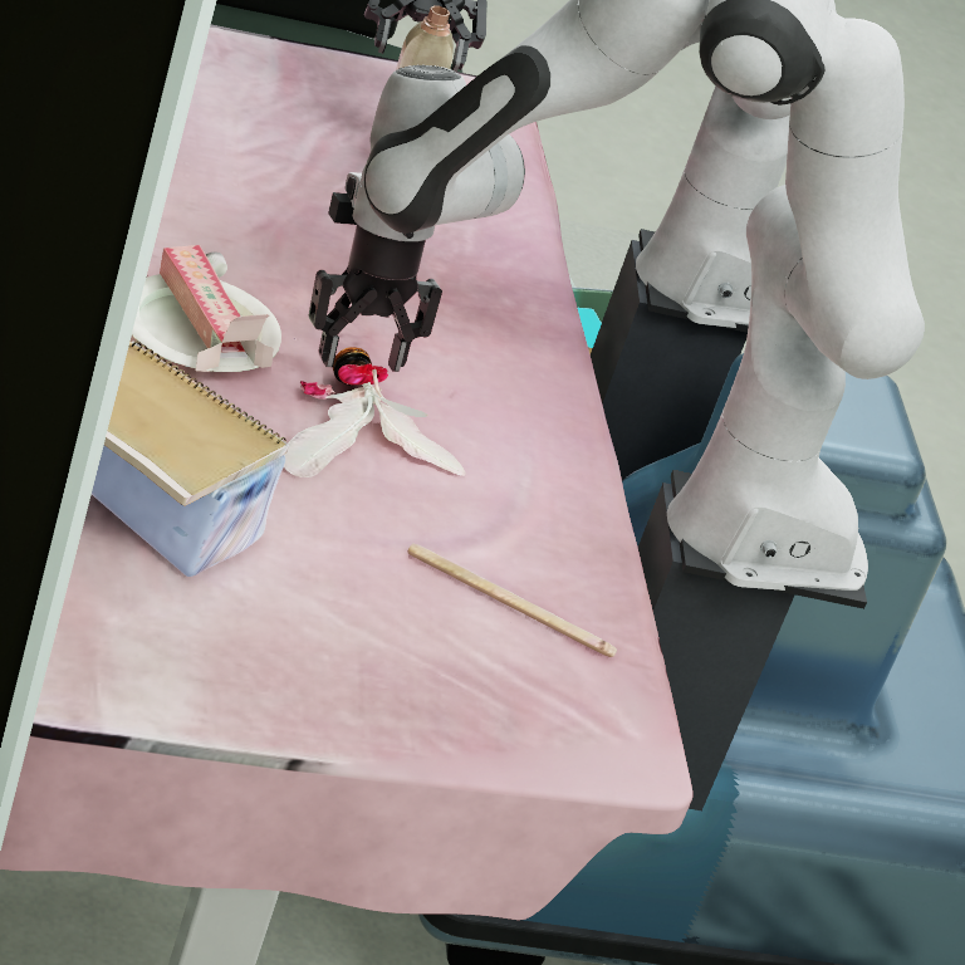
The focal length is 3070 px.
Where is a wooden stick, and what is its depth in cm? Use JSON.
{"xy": [520, 603], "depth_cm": 309.0}
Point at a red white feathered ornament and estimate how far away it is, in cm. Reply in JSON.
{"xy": [357, 410], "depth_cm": 326.4}
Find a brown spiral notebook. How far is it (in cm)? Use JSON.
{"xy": [179, 420], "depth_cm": 301.8}
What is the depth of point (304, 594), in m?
3.02
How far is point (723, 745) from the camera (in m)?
3.40
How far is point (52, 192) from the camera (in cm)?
221.1
